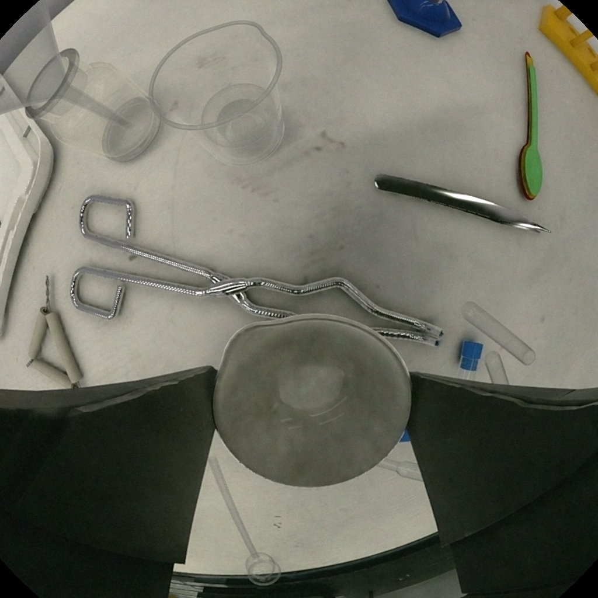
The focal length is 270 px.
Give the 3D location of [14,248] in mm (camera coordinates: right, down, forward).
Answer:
(-223, -40, 128)

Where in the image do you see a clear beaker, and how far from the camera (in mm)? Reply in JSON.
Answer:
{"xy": [253, 62], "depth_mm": 82}

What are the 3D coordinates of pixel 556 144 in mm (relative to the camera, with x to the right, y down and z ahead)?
(196, -117, 116)

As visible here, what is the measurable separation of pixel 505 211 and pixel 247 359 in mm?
158

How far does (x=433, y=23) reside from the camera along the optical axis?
0.325 ft

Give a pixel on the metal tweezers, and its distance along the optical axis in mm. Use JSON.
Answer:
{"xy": [497, 210], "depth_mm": 122}

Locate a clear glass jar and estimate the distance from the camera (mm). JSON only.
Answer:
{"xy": [118, 123], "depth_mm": 92}

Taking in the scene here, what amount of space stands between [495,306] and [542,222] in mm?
73

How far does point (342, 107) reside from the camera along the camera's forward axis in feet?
0.40

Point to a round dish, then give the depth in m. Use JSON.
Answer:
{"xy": [294, 388], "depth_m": 0.104}

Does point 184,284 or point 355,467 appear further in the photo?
point 184,284

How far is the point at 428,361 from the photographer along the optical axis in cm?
14.8

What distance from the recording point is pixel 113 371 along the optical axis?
156 millimetres

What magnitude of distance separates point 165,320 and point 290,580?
35.2 cm

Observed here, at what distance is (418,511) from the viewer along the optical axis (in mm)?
175

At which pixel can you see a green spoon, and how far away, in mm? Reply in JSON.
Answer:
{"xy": [534, 179], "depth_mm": 118}

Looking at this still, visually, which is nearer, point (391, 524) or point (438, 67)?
point (438, 67)

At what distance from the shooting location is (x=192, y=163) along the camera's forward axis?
0.13 meters

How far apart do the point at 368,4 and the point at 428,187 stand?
0.15 m

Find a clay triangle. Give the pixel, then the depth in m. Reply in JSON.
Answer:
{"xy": [51, 317], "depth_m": 0.141}

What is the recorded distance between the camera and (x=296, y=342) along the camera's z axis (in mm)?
99

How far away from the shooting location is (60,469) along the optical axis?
0.78 inches
